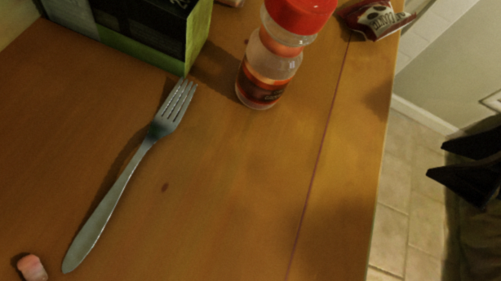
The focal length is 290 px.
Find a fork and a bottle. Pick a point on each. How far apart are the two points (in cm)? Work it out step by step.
Fork: at (83, 239), depth: about 21.4 cm
Bottle: at (274, 42), depth: about 23.0 cm
Gap in the image plane: about 21.0 cm
Depth gap = 23.0 - 21.4 = 1.6 cm
Total distance = sqrt(gap in the image plane^2 + depth gap^2) = sqrt(21.0^2 + 1.6^2) = 21.1 cm
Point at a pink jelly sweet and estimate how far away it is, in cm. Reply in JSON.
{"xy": [32, 272], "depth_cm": 19.3}
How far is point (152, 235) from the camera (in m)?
0.233
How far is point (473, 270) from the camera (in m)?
1.374
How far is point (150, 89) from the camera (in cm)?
27.9
